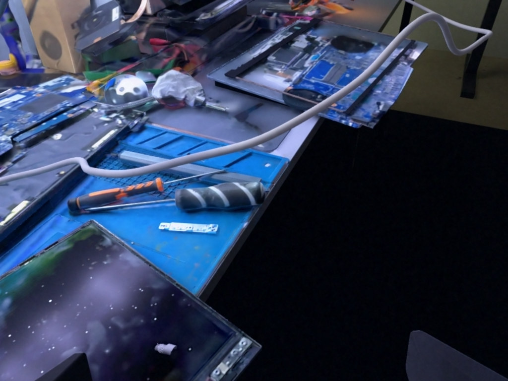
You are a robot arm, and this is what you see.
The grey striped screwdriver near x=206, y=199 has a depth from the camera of 386 mm.
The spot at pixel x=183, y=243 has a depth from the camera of 366 mm.
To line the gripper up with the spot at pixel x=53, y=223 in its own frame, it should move 194 mm left and 88 mm down.
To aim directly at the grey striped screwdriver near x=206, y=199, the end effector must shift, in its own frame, down.
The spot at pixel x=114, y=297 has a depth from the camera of 310 mm.
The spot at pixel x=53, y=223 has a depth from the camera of 392 mm.
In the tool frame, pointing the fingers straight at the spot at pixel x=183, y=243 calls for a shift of 58 mm left and 94 mm down.
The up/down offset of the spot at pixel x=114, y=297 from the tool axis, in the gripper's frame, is 108 mm down.
